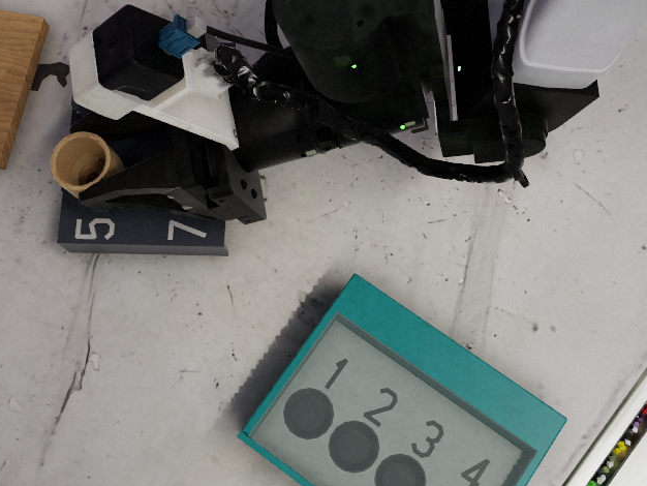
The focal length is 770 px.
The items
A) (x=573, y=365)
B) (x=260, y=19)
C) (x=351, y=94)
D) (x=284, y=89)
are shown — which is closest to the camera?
(x=284, y=89)

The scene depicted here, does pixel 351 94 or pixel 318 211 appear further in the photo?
pixel 318 211

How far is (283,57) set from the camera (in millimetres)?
405

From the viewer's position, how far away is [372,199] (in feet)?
1.676

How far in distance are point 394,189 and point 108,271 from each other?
7.66 inches

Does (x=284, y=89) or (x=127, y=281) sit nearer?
(x=284, y=89)

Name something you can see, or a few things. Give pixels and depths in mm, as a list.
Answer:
- teal box (370, 382): 439 mm
- cup (68, 163): 471 mm

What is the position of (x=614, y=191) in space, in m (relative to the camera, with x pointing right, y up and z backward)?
(0.191, 0.034, -0.510)

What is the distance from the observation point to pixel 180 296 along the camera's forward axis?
495mm

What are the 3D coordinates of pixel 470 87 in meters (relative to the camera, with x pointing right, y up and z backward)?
(0.075, 0.079, -0.395)

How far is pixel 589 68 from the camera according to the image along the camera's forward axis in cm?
36.4

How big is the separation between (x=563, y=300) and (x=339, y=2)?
0.254 meters

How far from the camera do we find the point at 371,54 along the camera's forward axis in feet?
1.139

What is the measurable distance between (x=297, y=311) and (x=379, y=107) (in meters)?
0.149

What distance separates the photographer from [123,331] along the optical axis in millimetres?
489

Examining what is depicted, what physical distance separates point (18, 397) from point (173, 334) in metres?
0.103

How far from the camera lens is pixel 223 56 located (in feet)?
1.138

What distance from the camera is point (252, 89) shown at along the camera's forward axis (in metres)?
0.342
